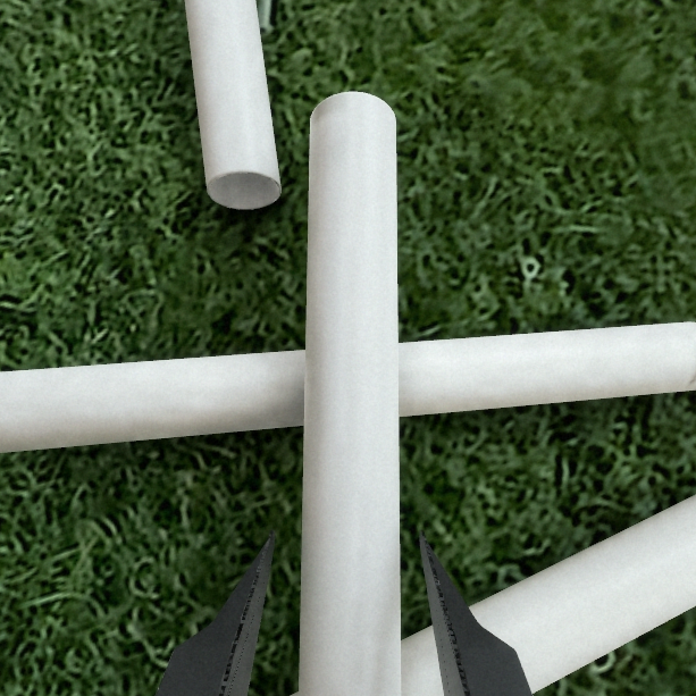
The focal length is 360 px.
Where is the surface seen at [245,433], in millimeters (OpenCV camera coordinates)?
(-44, 36, 153)

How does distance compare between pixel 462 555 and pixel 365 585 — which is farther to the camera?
pixel 462 555

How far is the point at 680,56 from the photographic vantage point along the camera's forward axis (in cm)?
18.8

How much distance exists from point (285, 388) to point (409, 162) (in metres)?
0.123

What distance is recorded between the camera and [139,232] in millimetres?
159

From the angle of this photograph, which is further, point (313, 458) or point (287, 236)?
point (287, 236)

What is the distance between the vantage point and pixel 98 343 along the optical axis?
0.504ft

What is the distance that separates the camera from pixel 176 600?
14.5 cm

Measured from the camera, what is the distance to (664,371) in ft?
0.453

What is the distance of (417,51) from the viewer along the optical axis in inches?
6.99

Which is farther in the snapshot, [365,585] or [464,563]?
[464,563]

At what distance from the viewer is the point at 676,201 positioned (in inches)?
7.04

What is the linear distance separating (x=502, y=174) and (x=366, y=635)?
0.192m

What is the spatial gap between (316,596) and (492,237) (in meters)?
0.160

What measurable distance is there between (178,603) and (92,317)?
12.3cm

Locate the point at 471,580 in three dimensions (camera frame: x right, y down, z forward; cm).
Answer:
(5.3, 10.0, 15.3)

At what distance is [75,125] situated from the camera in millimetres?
163
